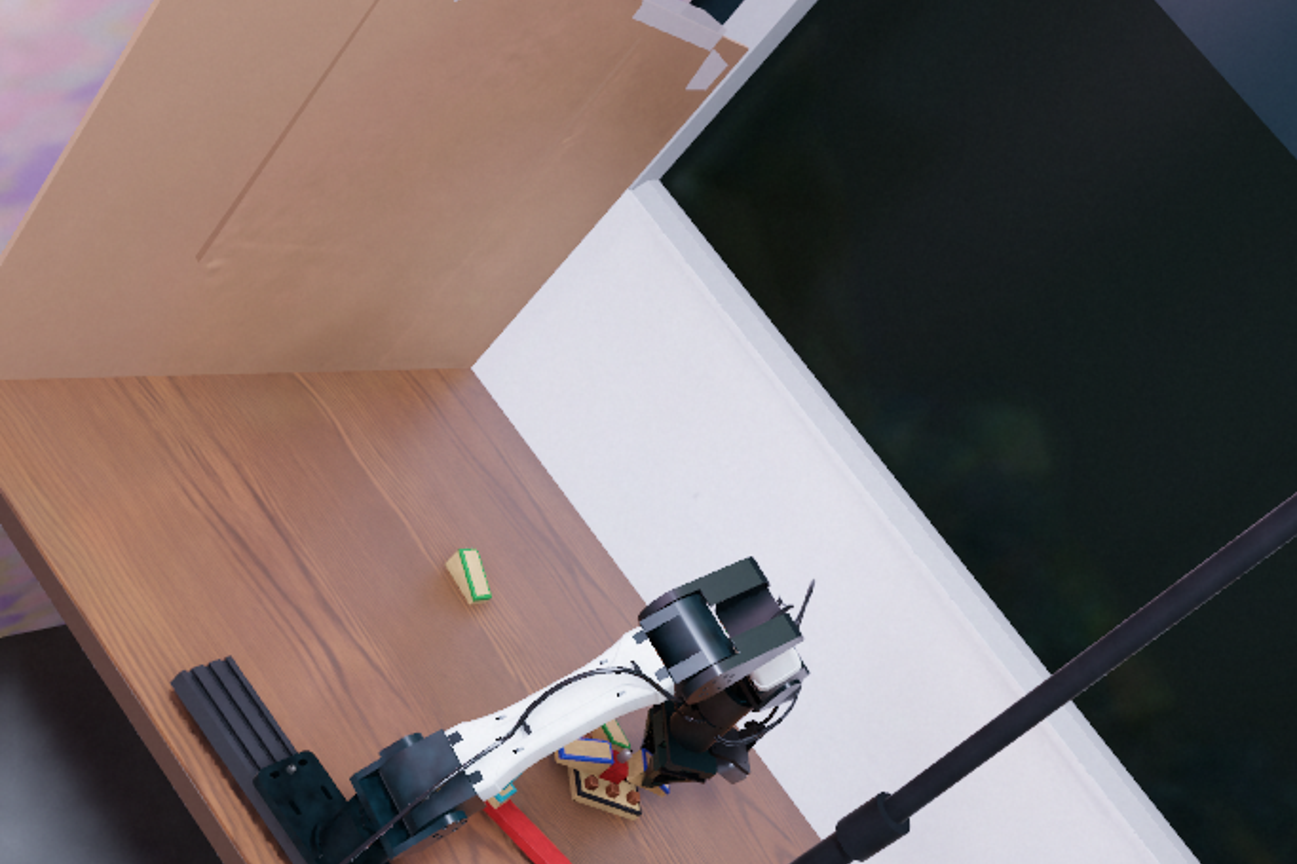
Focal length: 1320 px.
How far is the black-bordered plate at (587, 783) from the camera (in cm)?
162.3
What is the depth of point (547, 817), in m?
1.476
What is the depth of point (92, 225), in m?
1.205
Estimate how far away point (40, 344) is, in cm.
130.1
